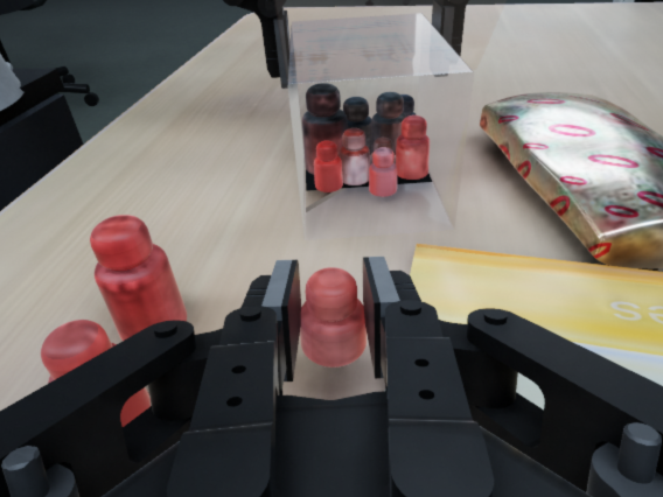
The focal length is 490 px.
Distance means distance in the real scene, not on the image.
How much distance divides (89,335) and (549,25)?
0.598 m

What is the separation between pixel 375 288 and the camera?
13.0 centimetres

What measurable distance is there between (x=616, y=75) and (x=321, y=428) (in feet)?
1.524

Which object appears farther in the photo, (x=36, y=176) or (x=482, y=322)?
(x=36, y=176)

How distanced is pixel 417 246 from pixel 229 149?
0.563ft

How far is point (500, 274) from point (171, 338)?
158mm

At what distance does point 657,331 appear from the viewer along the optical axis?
187mm

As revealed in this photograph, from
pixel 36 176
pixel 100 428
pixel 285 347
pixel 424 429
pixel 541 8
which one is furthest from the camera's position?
pixel 541 8

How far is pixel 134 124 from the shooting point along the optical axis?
39.0 cm

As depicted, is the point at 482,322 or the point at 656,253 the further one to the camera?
the point at 656,253

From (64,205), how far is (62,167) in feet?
0.183

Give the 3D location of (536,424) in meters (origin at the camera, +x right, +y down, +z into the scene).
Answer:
(0.044, 0.038, 0.104)

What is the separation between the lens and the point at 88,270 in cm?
24.6

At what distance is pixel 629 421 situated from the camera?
0.077m

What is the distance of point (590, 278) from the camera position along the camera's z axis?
212 mm

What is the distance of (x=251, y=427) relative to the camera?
6.7 cm

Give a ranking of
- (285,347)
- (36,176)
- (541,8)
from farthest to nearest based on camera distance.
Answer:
(541,8) > (36,176) > (285,347)

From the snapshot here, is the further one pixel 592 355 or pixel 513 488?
pixel 592 355

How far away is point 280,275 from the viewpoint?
0.462ft

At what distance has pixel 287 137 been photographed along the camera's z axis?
0.358m

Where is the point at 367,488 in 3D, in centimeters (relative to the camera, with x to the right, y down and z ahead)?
(0.5, 3.3, 6.7)

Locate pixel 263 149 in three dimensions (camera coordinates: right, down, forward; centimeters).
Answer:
(-4.8, -7.0, 34.3)

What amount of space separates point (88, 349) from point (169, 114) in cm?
29.5
